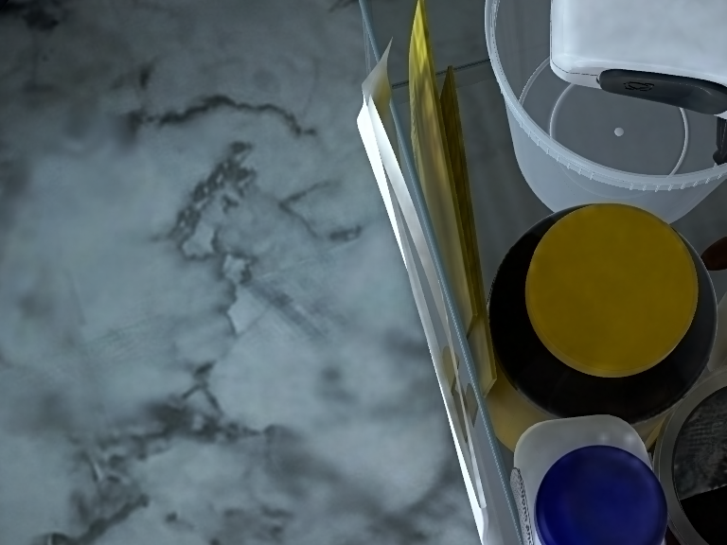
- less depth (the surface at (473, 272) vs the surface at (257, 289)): the surface at (473, 272)
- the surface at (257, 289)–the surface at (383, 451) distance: 83 millimetres
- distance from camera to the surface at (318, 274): 783 millimetres
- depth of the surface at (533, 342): 630 millimetres
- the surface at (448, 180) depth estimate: 628 millimetres
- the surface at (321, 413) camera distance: 770 millimetres
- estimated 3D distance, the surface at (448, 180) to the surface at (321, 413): 172 millimetres
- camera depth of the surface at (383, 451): 766 millimetres
